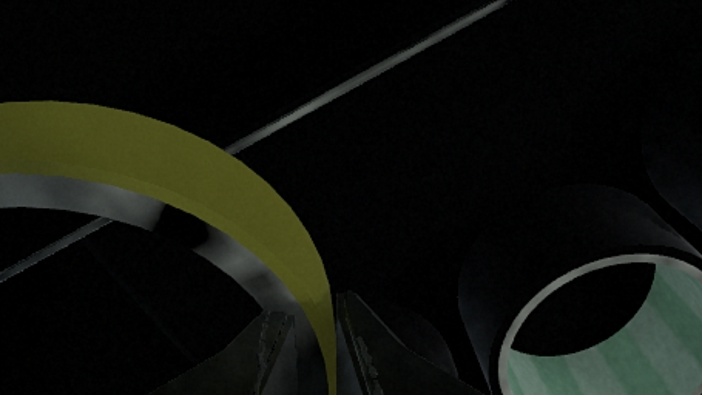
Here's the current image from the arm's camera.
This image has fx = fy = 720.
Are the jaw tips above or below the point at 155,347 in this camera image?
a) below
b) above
b
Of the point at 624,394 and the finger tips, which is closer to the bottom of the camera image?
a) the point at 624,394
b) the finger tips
a
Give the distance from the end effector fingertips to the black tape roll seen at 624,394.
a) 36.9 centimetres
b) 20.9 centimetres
b
